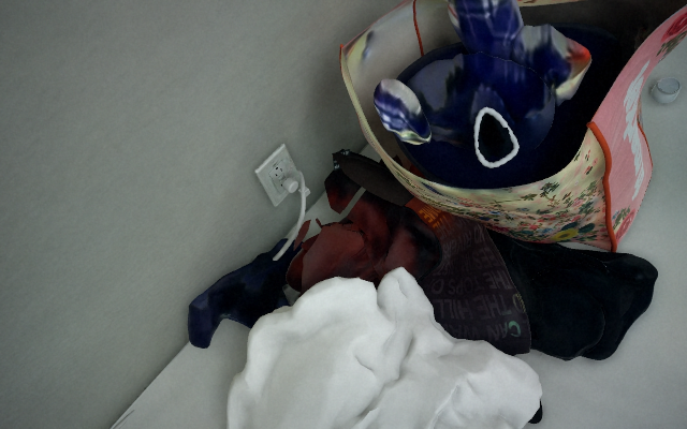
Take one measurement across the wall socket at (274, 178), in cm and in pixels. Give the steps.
Real span ≈ 6.8 cm
Edges: (264, 189), (292, 161)
Apparent span = sqrt((292 - 264)^2 + (189 - 161)^2) = 40 px
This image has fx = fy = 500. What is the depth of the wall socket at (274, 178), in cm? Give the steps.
Distance from the camera = focal length * real span / apparent span = 500 * 6.8 / 40 = 85.0 cm
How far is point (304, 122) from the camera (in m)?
0.84
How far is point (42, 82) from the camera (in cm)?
47.4
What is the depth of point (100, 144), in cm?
55.8
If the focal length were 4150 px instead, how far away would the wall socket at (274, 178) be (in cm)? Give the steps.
Distance from the camera = focal length * real span / apparent span = 4150 * 6.8 / 40 = 705.5 cm
